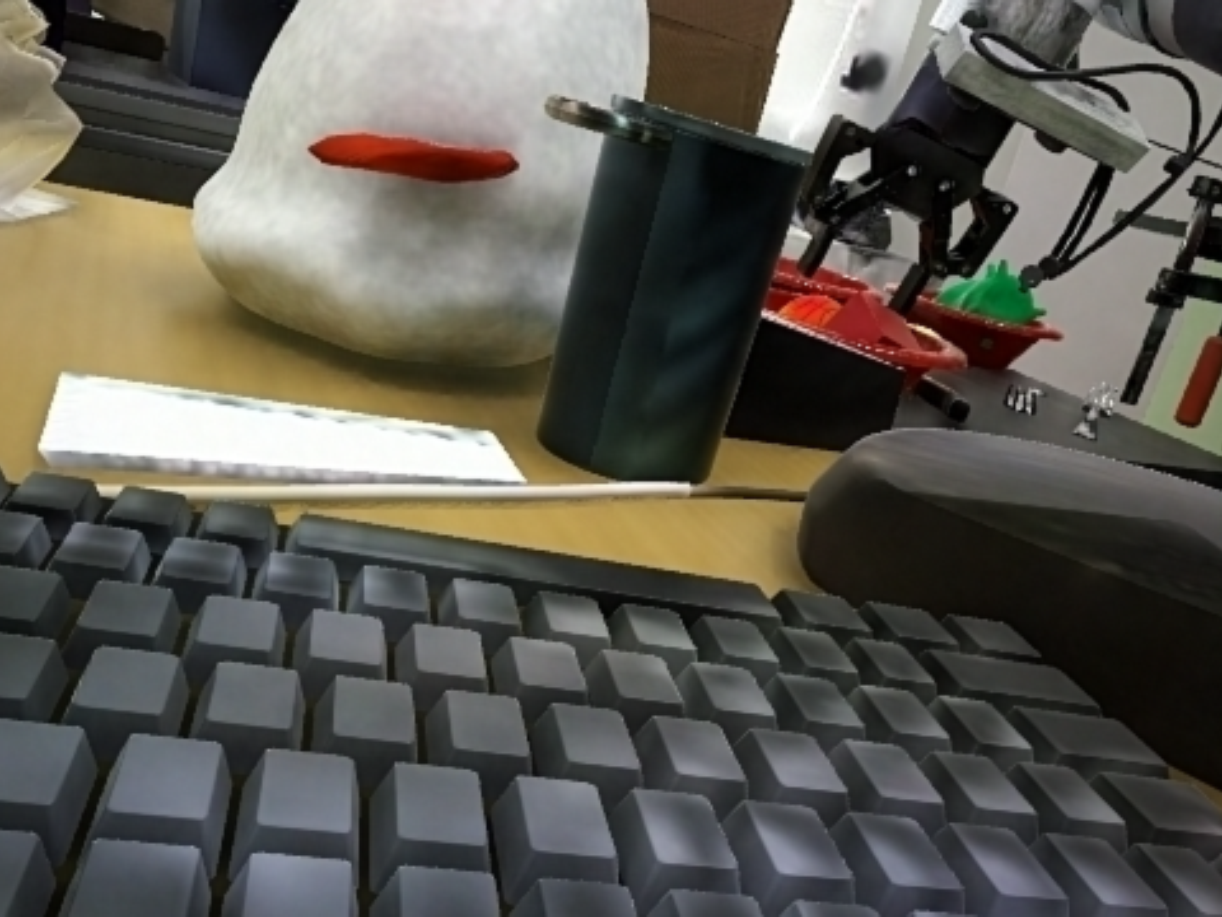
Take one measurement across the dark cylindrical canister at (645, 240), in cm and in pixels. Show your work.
Real size ≈ 12.4 cm
Opposite edges: (578, 467), (683, 114)
Size in the image = sqrt((683 - 578)^2 + (467 - 114)^2) = 368 px
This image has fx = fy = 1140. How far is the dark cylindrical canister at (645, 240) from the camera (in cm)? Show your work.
Depth = focal length * real size / size in the image = 1140 * 12.4 / 368 = 38.4 cm
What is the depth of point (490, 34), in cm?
42.1
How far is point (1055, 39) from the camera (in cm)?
69.4
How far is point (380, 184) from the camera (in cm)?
42.7
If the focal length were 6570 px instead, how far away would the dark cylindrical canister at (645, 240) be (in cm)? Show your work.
Depth = focal length * real size / size in the image = 6570 * 12.4 / 368 = 221.4 cm
